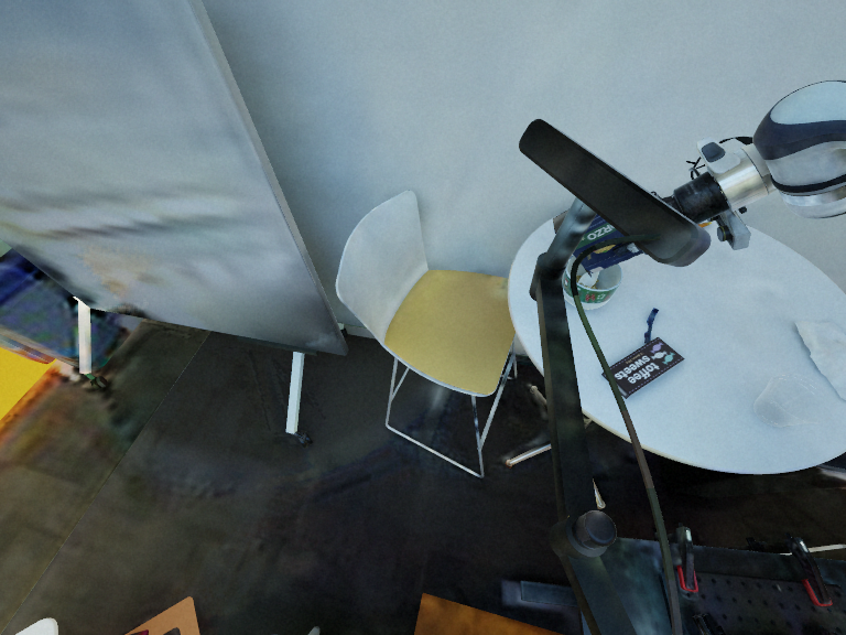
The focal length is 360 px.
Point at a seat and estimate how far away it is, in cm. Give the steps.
Location: (427, 311)
Edges: (390, 198), (481, 447)
Apparent span = sqrt((481 - 390)**2 + (447 - 198)**2) = 265 px
Physical span ~ 94.3 cm
Depth = focal length * physical span / apparent span = 360 * 94.3 / 265 = 128.1 cm
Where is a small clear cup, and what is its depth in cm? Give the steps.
Location: (790, 396)
Edges: (794, 372), (794, 425)
Apparent span = 425 - 372 = 53 px
Physical span ~ 9.4 cm
Depth = focal length * physical span / apparent span = 360 * 9.4 / 53 = 63.8 cm
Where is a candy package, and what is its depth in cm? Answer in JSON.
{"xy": [646, 359], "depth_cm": 73.2}
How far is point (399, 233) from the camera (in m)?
1.188
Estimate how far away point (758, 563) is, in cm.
67.6
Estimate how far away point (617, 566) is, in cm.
68.8
